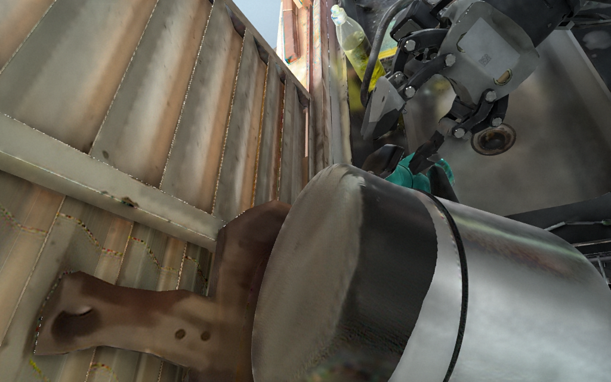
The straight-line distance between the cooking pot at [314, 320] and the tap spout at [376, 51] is 0.477 m.
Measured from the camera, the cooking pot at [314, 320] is 0.158 m away.
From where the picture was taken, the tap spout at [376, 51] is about 0.513 m away.
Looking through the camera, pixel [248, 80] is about 0.425 m away.
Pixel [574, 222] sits 0.421 m from the camera.
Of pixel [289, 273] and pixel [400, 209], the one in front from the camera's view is pixel [400, 209].
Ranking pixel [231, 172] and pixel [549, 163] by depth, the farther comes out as pixel [549, 163].
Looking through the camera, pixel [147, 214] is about 0.245 m away.
